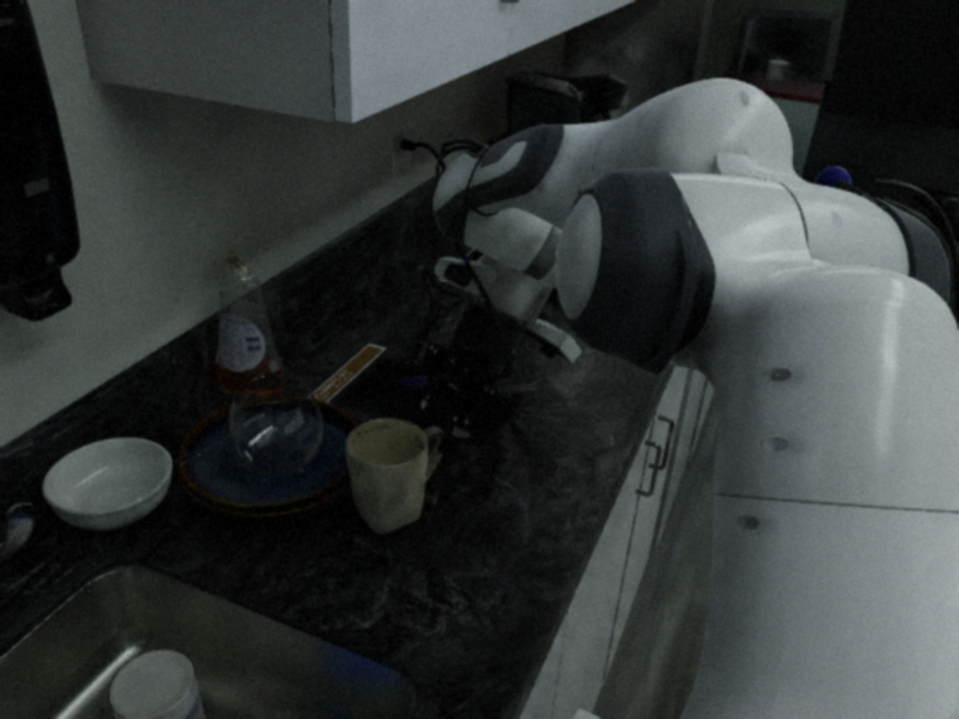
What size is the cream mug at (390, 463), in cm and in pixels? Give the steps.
True size ≈ 13.4 cm
Opposite edges: (376, 533), (400, 419)
Size in the image = √((400 − 376)² + (533 − 419)²) = 116 px
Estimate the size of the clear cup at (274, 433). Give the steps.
True size ≈ 12.9 cm
Opposite edges: (274, 374), (274, 475)
Size in the image = 475 − 374 = 101 px
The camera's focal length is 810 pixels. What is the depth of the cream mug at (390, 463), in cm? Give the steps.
Distance from the camera = focal length × true size / size in the image = 810 × 13.4 / 116 = 93.6 cm
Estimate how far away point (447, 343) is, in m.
1.344
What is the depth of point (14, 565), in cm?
88.5
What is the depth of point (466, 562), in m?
0.921
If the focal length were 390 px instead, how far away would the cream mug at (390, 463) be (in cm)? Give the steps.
Distance from the camera = focal length × true size / size in the image = 390 × 13.4 / 116 = 45.1 cm
